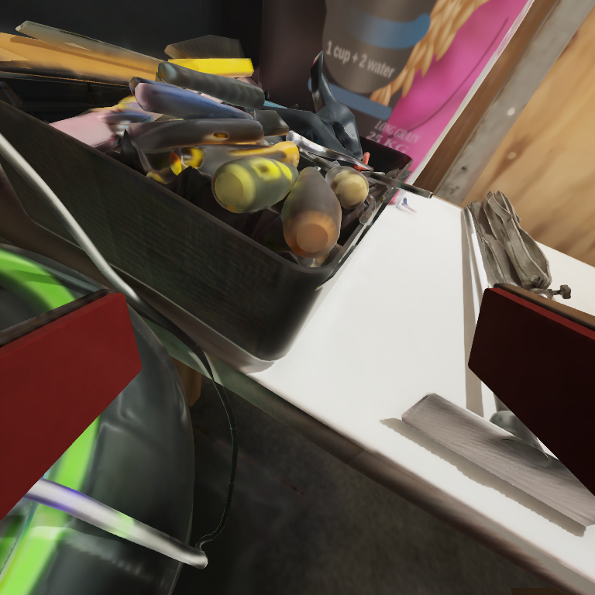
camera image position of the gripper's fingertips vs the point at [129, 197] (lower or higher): lower
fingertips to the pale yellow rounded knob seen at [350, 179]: 16cm
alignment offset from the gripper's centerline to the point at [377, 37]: right by 9cm and up by 21cm
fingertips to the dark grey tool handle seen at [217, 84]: 28cm
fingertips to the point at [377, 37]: 41cm
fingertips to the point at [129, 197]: 14cm
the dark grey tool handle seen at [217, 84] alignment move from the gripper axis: left by 8cm and up by 13cm
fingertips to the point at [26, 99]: 28cm
